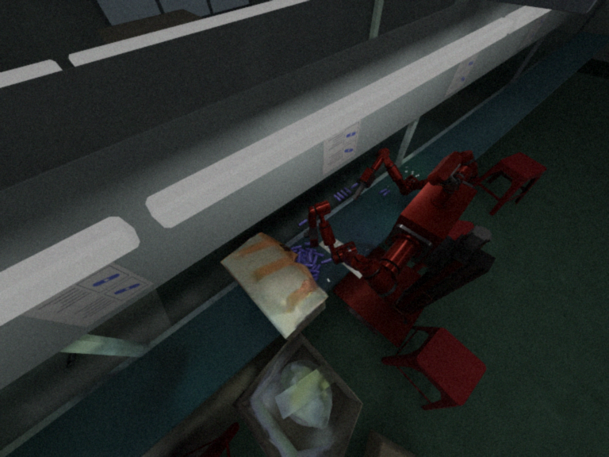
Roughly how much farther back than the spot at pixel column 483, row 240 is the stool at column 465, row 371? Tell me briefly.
The gap is 382 mm.

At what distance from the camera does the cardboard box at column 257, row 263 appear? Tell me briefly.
1049 mm, roughly.

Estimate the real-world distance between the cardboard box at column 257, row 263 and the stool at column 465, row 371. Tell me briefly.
That's roughly 1264 mm.

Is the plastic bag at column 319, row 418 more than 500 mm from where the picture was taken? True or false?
True.

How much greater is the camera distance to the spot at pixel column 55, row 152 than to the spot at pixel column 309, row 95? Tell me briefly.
Roughly 105 mm.

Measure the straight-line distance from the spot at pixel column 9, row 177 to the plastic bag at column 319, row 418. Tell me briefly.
The distance is about 1701 mm.

